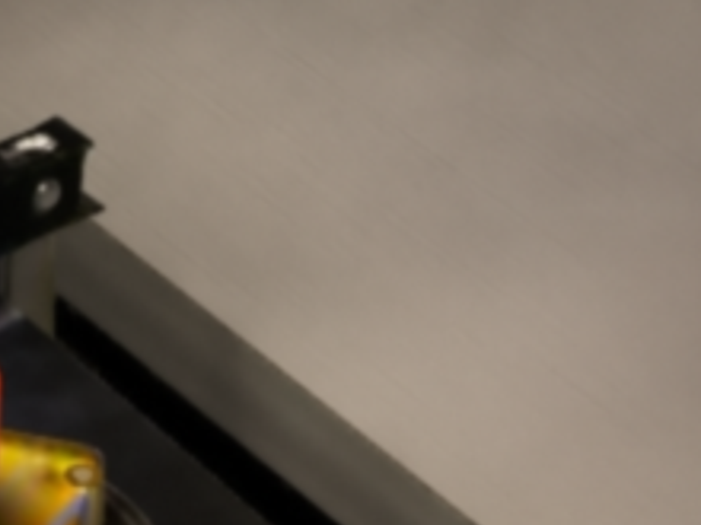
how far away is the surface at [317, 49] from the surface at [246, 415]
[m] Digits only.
0.172

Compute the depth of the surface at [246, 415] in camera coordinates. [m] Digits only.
1.099

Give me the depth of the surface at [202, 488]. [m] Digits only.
0.964

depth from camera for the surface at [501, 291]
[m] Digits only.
1.116

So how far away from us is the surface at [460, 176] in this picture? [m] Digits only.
1.167

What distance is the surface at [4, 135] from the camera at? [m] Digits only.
1.170

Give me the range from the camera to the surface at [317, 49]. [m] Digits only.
1.225

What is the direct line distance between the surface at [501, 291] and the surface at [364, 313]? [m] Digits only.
0.044

